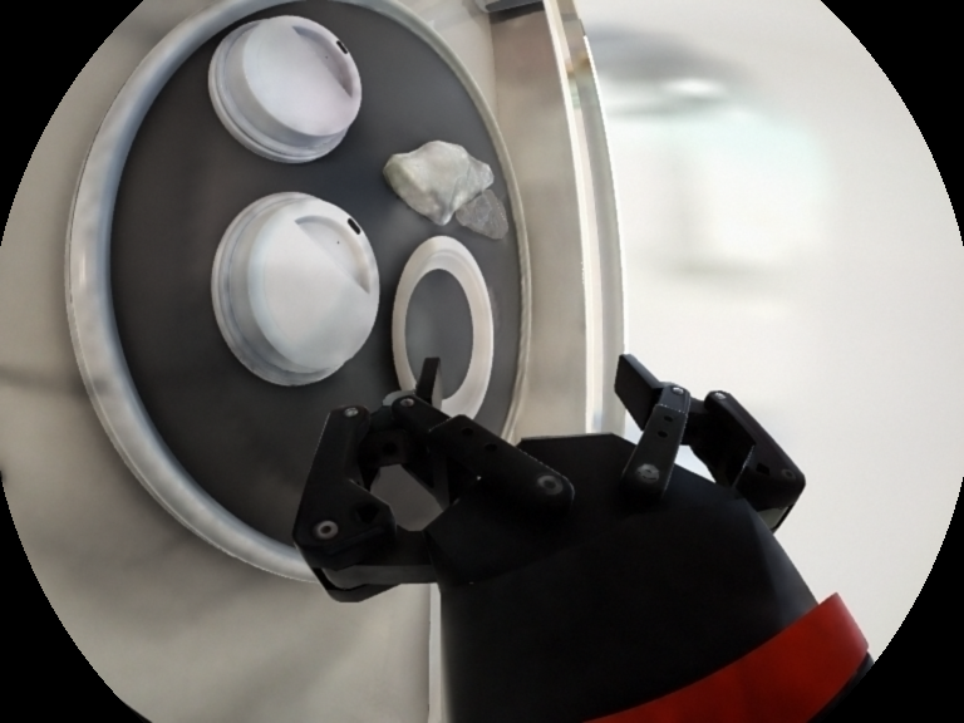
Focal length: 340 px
Which one's nearer to the gripper jaws — point (403, 40) or the crumpled tissue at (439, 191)?
Answer: the crumpled tissue
how to center the jaws on point (423, 188)? left or right, up or down, how much
Roughly is fine.
Answer: 6 cm to the left, 9 cm up
How far ahead of the fingertips, in the direction they point, is point (357, 162)? Roughly is fine.
Answer: 5 cm
Estimate the sideways and vertical offset of point (357, 162) from the gripper's line of sight. Roughly is fine.
Answer: 9 cm to the left, 11 cm up
How far must the end effector move forward until its tips are level with point (423, 188)? Roughly is fine.
Answer: 9 cm
